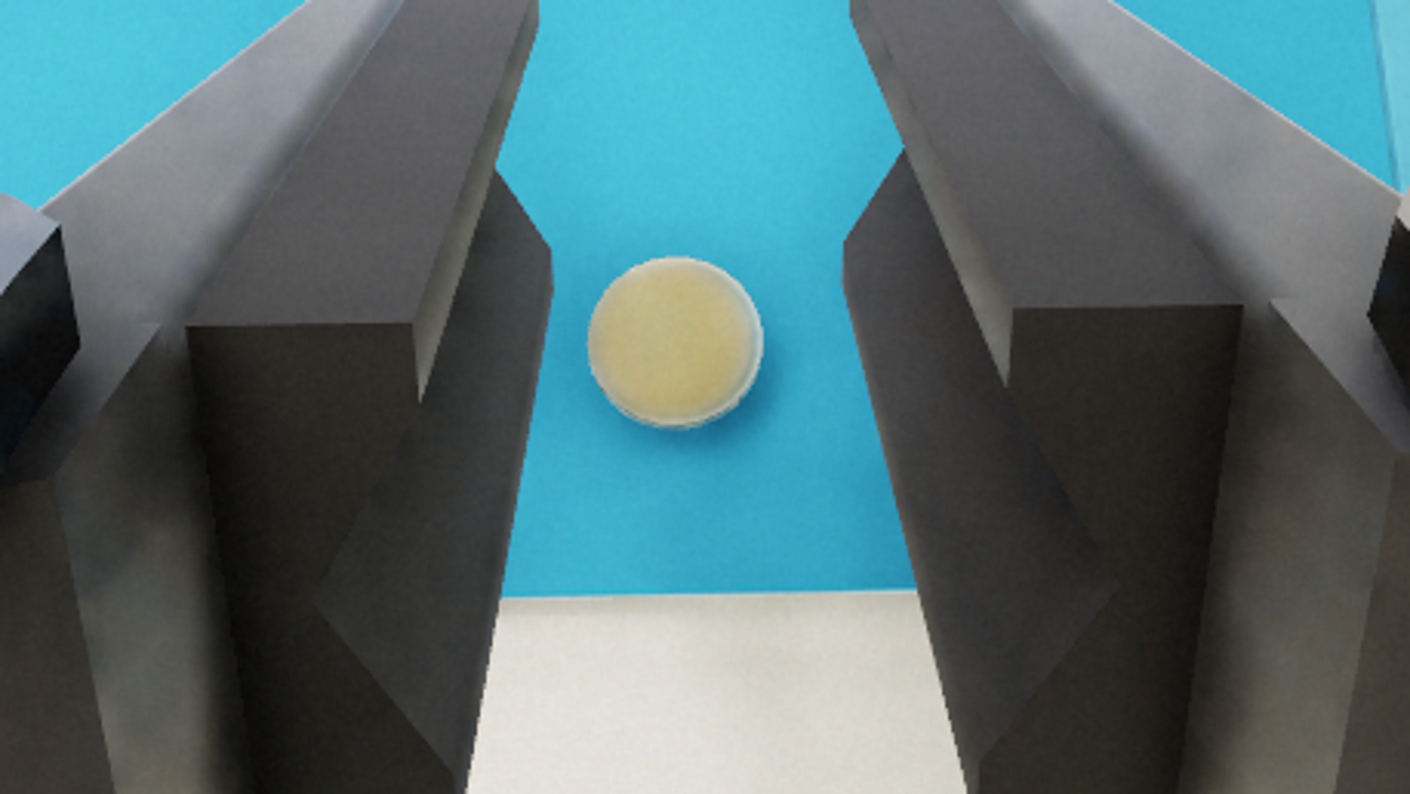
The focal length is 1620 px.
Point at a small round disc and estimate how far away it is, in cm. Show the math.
Location: (648, 364)
Endpoints: (588, 344), (762, 344)
Size in the image = 762 - 588 = 174 px
Actual size ~ 1.4 cm
Depth = focal length * actual size / size in the image = 1620 * 1.4 / 174 = 13.0 cm
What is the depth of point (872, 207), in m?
0.107
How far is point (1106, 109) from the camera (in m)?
0.071
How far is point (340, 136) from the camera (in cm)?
7.2
